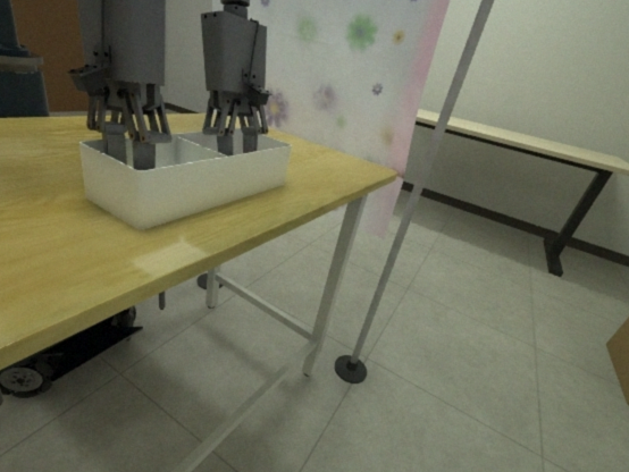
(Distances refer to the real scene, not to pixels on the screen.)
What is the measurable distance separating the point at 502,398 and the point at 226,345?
3.357 ft

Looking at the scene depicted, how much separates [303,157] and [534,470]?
1.15 metres

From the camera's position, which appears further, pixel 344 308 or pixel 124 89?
pixel 344 308

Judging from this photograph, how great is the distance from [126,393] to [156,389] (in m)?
0.08

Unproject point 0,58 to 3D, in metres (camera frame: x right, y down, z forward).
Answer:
(-0.623, -0.352, 0.650)

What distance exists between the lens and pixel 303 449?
94.1 cm

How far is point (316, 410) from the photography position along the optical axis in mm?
1059

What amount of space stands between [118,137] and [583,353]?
6.626ft

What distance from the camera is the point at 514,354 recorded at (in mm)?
1511

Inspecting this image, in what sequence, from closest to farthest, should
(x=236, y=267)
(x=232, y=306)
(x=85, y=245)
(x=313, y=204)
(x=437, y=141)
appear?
(x=85, y=245), (x=313, y=204), (x=437, y=141), (x=232, y=306), (x=236, y=267)

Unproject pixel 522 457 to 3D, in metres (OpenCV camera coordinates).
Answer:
(0.641, 0.686, 1.076)

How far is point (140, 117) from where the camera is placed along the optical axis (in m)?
0.35

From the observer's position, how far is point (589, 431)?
4.023ft

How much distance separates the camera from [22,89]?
0.70 meters

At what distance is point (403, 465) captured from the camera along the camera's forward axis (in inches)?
38.09

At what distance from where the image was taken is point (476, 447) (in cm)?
107.1

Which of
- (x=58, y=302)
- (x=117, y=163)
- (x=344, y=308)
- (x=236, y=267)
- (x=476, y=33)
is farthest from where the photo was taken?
(x=236, y=267)

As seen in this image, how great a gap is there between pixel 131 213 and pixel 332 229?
188.3cm

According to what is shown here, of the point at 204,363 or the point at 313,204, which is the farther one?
the point at 204,363

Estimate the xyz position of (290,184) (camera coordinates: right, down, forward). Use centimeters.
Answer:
(-4.6, -9.5, 62.9)

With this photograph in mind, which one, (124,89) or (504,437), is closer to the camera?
(124,89)

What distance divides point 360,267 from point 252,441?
1.12m

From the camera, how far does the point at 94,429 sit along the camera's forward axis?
86.1 centimetres
